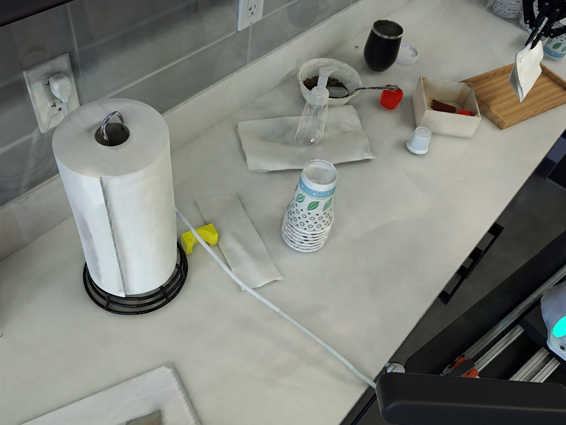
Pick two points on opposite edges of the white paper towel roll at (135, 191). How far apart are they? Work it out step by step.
Physical size ≈ 13.5 cm
Edge pixels: (72, 210), (172, 181)
Size in the image = √((172 - 72)² + (210 - 181)²) = 104 px
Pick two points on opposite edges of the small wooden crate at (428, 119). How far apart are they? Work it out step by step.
Physical size ≈ 16.1 cm
Edge pixels: (412, 102), (479, 112)
Size in the image = √((479 - 412)² + (112 - 102)²) = 68 px
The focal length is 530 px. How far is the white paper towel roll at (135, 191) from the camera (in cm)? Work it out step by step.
Distance = focal length · physical size / size in the image = 530 · 13.5 / 104 = 68.8 cm
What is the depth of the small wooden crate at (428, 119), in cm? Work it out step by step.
Distance = focal length · physical size / size in the image = 530 · 16.1 / 68 = 125.5 cm
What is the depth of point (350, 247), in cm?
100.7
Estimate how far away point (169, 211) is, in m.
0.750
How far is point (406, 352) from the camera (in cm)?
183.0
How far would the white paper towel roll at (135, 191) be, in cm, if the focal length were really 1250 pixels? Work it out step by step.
Distance = focal length · physical size / size in the image = 1250 · 13.5 / 104 = 162.3 cm
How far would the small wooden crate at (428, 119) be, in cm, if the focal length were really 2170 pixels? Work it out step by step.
Distance = focal length · physical size / size in the image = 2170 · 16.1 / 68 = 513.8 cm
